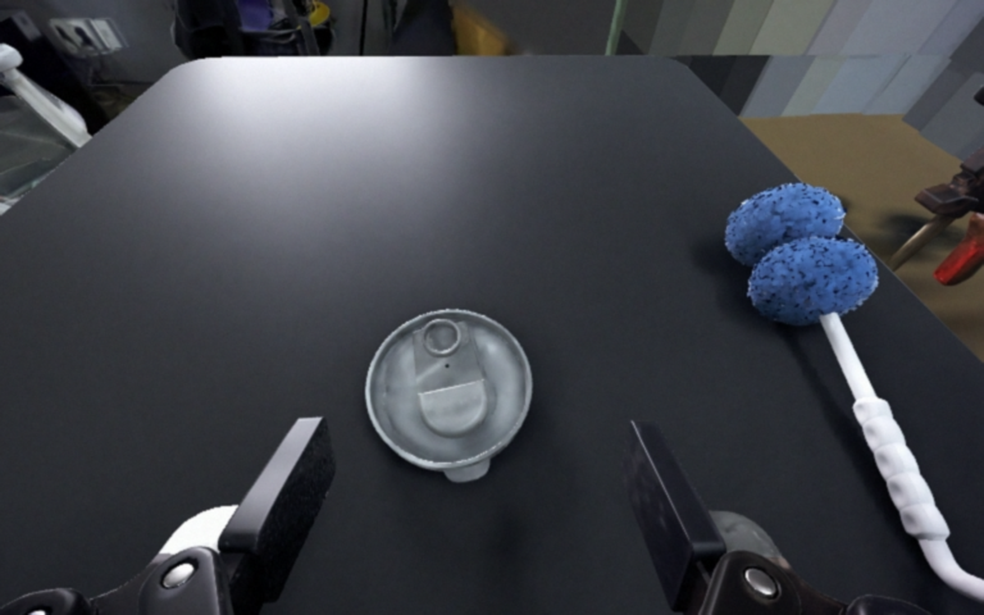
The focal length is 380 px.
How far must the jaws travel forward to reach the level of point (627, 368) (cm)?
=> about 9.2cm
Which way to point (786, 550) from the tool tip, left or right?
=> right
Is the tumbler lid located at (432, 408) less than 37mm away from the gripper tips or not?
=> no
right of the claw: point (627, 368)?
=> yes
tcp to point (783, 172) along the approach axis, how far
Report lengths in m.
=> about 0.286m
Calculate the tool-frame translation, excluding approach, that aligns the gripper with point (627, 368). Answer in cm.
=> 8.5cm to the right, 4.7cm down
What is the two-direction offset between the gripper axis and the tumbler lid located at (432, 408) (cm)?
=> 2.6cm to the left, 4.5cm down
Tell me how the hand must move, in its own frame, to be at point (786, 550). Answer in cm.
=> 13.6cm to the right, 8.7cm down, 1.0cm forward
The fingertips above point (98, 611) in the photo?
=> yes
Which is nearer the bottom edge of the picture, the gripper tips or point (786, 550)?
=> point (786, 550)
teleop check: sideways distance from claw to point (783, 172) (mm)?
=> 283mm to the right
